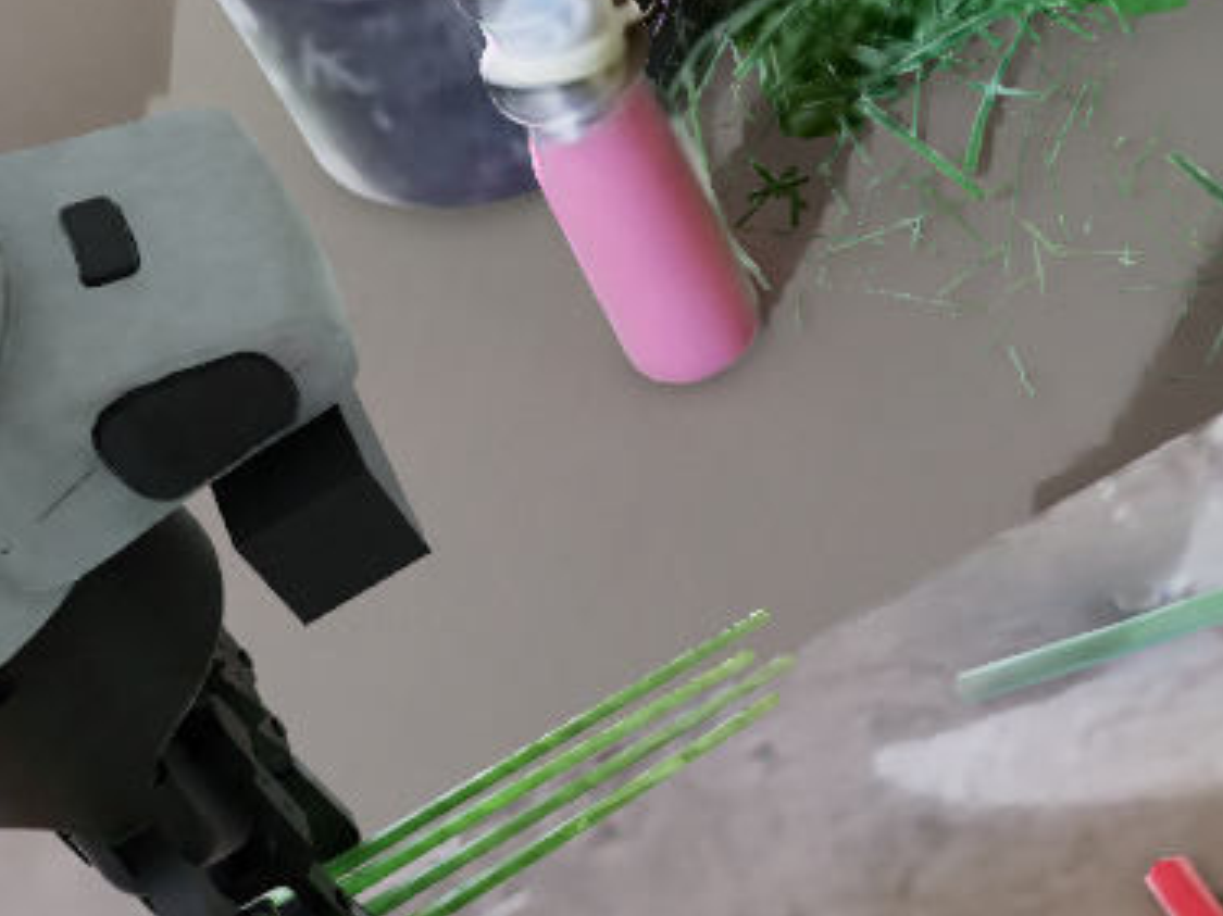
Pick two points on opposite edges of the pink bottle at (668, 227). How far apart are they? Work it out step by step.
True size ≈ 7.1 cm
Endpoints: (584, 268), (717, 204)
Size in the image = √((717 − 584)² + (268 − 204)²) = 148 px
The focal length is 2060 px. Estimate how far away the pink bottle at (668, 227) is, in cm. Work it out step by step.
Distance from the camera = focal length × true size / size in the image = 2060 × 7.1 / 148 = 98.8 cm
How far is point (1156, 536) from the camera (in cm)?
54.2
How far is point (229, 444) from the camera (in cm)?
33.1
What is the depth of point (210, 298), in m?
0.324
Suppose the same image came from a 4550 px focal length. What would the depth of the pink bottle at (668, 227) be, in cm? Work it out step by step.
Distance from the camera = focal length × true size / size in the image = 4550 × 7.1 / 148 = 218.3 cm
